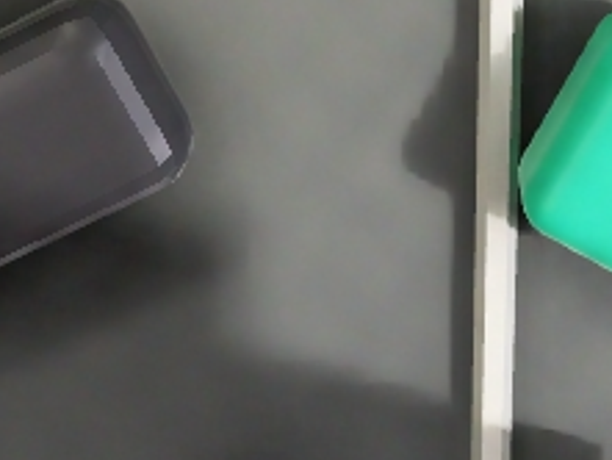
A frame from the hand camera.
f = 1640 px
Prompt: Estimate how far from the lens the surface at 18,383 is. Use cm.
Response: 15.4 centimetres.

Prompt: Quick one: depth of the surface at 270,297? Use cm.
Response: 15.0 centimetres.

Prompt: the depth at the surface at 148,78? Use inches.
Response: 5.3 inches.

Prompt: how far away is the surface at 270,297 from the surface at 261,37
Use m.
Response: 0.024 metres.

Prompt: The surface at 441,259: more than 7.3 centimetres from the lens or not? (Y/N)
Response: Y.

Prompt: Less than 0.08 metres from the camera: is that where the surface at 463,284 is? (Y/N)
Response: N.

